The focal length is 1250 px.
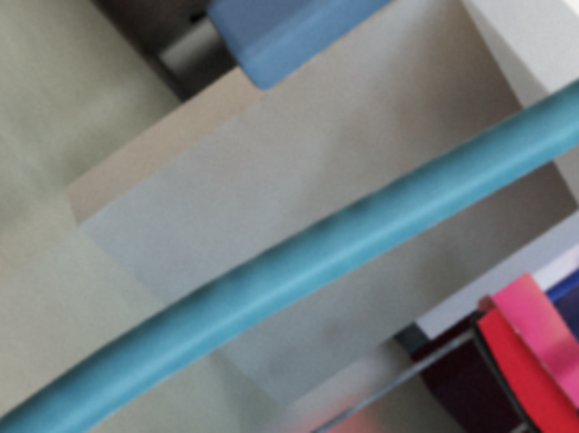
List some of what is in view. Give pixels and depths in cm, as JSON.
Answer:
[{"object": "cord", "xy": [360, 227], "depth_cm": 16.3}]

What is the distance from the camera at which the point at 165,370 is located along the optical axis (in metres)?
0.161

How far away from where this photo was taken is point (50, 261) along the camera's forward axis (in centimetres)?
191.2

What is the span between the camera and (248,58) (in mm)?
327

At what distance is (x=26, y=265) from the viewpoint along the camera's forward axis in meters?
1.811

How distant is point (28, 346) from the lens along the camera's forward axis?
5.340 feet

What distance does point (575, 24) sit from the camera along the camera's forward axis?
1.829 m

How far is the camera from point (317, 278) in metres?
0.163
